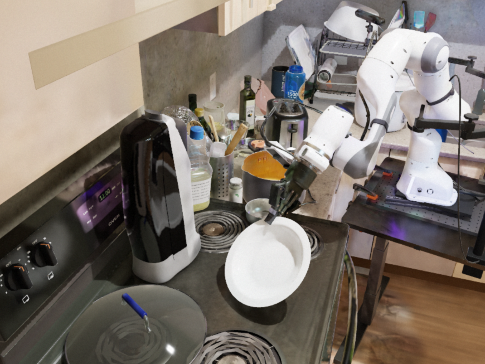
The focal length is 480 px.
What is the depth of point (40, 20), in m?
0.59
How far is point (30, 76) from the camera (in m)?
0.58
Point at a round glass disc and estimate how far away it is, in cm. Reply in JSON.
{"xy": [171, 324], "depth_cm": 104.4}
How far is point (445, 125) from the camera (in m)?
1.21
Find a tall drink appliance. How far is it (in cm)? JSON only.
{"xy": [168, 213], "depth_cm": 116.8}
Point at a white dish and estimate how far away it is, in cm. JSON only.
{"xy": [268, 268], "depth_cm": 119.7}
